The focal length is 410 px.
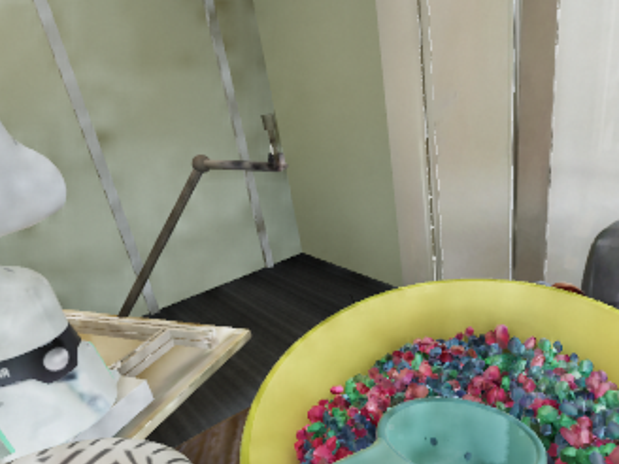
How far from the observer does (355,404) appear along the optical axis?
18.4 centimetres

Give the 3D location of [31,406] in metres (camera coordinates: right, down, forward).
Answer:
(-0.343, 0.239, 0.654)

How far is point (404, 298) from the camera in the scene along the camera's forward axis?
22.8 centimetres

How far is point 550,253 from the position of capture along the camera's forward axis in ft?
5.169

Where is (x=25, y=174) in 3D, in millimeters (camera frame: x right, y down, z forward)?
(-325, -66, 629)

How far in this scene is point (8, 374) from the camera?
0.639 metres

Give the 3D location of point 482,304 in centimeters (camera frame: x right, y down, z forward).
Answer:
(10.4, 4.3, 21.7)

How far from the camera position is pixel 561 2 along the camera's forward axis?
4.257 feet

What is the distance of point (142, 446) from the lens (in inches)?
8.58

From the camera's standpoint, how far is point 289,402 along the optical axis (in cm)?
18.3

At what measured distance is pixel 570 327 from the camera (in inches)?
7.17

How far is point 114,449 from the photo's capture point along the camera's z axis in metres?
0.221
